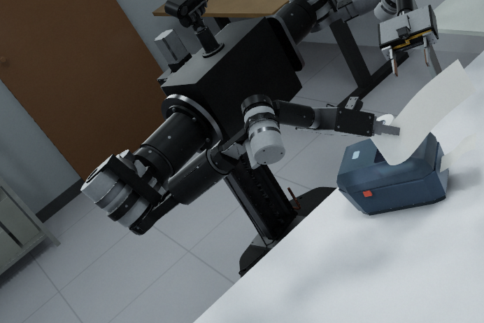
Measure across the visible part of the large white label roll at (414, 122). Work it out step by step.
Real size: about 24.4 cm
Edges: (378, 149), (470, 81)
Size in the image = sqrt((470 - 378)^2 + (149 - 81)^2) = 114 px
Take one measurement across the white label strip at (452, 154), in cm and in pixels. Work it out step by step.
Real size: about 10.3 cm
Edges: (440, 164), (476, 138)
Size in the image = sqrt((476 - 440)^2 + (164 - 138)^2) = 44 px
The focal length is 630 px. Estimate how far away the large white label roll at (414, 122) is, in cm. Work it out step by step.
Depth = focal length * real size / size in the image = 630 * 24.4 / 114 = 134.8 cm
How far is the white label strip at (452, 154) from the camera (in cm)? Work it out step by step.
Depth = focal length * real size / size in the image = 630 * 10.3 / 44 = 147.5 cm
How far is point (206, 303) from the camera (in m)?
2.777
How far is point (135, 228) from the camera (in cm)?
124.2
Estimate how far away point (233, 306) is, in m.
1.499
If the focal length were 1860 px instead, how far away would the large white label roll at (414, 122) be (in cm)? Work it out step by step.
Depth = focal length * real size / size in the image = 1860 * 24.4 / 114 = 398.1 cm
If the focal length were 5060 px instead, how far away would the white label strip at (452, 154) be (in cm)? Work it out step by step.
Depth = focal length * real size / size in the image = 5060 * 10.3 / 44 = 1184.5 cm
